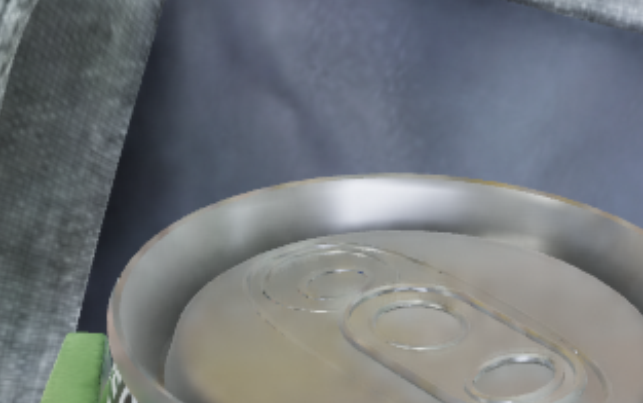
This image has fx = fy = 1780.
The depth of pixel (286, 93) is 293 mm.
The camera sees pixel (401, 212) at a depth of 176 mm.
Pixel (153, 241) and pixel (543, 157) differ in depth, and the closer of them is pixel (153, 241).
Pixel (72, 286) lies at roughly 286 mm from the camera.
Going straight from pixel (72, 286) to pixel (286, 93) covers 47 mm.
The distance between the camera and pixel (383, 91) comes out to 298 mm.
The depth at pixel (5, 377) is 287 mm.
